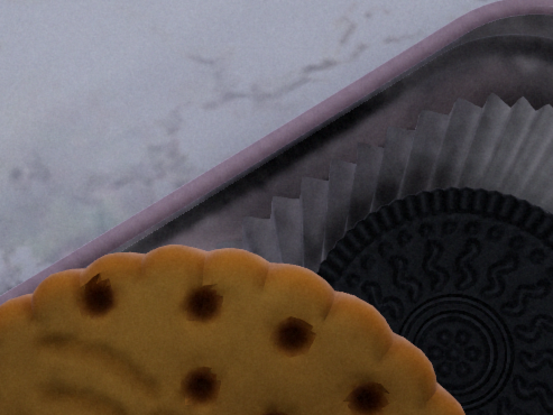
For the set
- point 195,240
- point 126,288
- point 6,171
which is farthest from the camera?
point 6,171

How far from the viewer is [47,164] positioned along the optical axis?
20.5 centimetres

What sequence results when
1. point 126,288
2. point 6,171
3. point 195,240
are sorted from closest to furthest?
point 126,288
point 195,240
point 6,171

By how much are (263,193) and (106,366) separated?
76 mm

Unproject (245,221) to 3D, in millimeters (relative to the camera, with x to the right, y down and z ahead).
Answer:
(-4, 2, 165)

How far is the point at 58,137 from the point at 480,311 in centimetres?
8.0

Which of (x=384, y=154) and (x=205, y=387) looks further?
(x=384, y=154)

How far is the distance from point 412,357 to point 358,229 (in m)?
0.085

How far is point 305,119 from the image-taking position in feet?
0.480

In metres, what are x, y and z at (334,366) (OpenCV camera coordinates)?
(0.004, 0.012, 0.089)

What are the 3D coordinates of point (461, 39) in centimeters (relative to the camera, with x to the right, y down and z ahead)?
(2.4, -2.2, 16.3)

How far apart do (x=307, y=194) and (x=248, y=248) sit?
1.1 cm

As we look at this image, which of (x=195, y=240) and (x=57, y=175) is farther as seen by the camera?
(x=57, y=175)

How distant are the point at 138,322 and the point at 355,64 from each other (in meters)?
0.137

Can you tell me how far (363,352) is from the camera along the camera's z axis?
0.089m

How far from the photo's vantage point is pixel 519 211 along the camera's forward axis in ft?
0.550

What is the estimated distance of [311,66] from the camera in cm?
21.8

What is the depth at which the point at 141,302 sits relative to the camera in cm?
8.9

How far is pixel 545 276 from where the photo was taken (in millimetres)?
167

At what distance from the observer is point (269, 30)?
0.221m

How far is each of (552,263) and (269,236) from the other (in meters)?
0.038

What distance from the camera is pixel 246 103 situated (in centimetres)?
21.4
